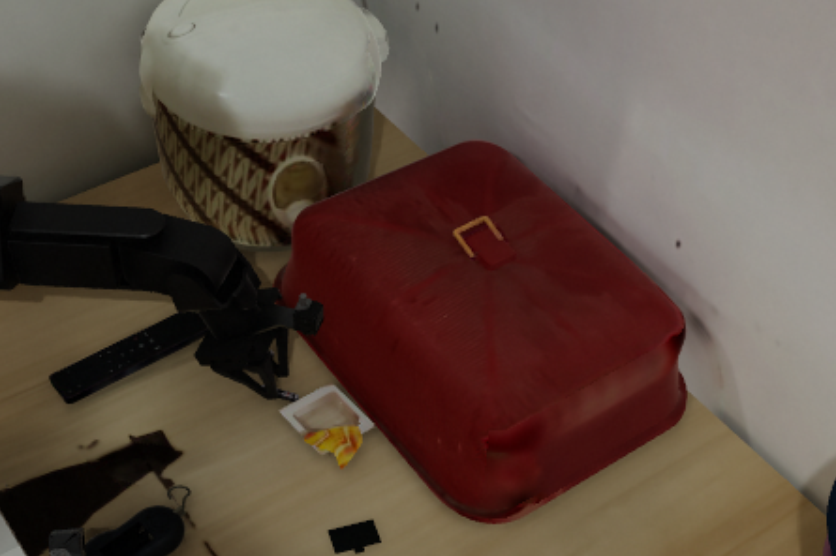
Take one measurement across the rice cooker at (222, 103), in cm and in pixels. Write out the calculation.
Actual size ~ 27.0 cm
Opposite edges: (139, 90), (373, 127)
Apparent size = sqrt((373 - 139)**2 + (127 - 90)**2) = 237 px
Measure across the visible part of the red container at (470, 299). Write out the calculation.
Actual size ~ 41.9 cm
Opposite edges: (370, 180), (610, 465)
Apparent size = sqrt((610 - 370)**2 + (465 - 180)**2) = 373 px
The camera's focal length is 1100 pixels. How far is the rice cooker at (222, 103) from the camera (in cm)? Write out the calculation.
Distance = focal length * actual size / apparent size = 1100 * 27.0 / 237 = 125.3 cm
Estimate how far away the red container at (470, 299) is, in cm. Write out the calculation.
Distance = focal length * actual size / apparent size = 1100 * 41.9 / 373 = 123.6 cm
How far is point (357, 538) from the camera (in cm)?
113.3
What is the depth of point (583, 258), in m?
1.20
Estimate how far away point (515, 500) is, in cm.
115.4
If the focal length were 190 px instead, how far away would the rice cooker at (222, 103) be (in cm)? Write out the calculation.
Distance = focal length * actual size / apparent size = 190 * 27.0 / 237 = 21.6 cm
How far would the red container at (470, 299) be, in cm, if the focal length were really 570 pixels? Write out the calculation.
Distance = focal length * actual size / apparent size = 570 * 41.9 / 373 = 64.0 cm
